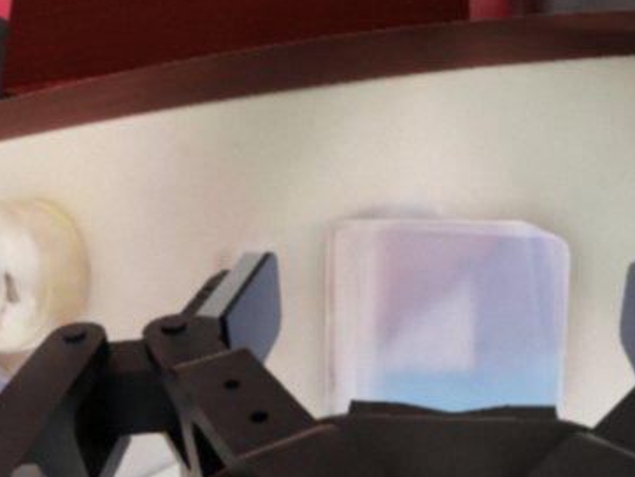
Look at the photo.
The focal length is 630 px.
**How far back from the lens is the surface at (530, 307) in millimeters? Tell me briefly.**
It's roughly 179 mm from the lens.

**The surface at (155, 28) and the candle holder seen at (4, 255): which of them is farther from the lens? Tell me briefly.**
The surface at (155, 28) is further away.

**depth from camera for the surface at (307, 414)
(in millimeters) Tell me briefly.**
About 80 mm from the camera.

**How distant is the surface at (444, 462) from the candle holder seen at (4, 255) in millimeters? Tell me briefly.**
It's about 181 mm.

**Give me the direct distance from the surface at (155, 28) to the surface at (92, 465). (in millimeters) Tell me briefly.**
Around 401 mm, point to point.

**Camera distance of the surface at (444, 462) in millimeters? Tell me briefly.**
The camera is 77 mm from the surface at (444, 462).

